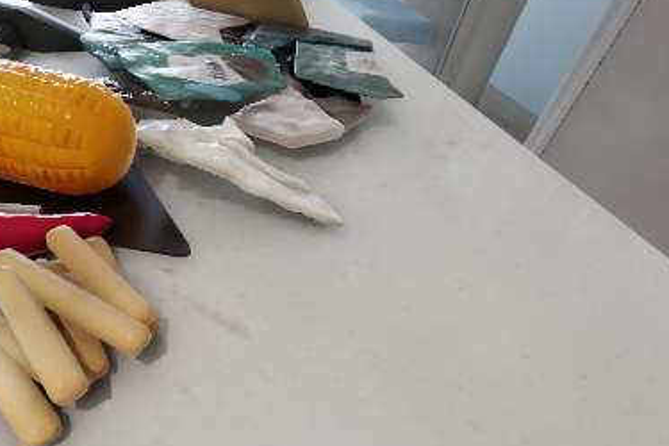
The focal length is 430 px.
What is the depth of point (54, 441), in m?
0.12
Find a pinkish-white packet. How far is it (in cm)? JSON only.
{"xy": [179, 20], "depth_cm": 31.1}
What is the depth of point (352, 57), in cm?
31.1
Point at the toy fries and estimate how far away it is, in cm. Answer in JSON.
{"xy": [63, 304], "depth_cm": 12.9}
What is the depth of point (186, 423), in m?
0.13
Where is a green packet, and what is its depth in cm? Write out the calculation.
Pixel: (195, 79)
Endpoints: (126, 71), (279, 71)
Size in pixels = 279 - 126 = 153 px
True size: about 9.1 cm
Distance from the camera = focal length * true size / size in pixels = 430 * 9.1 / 153 = 25.6 cm
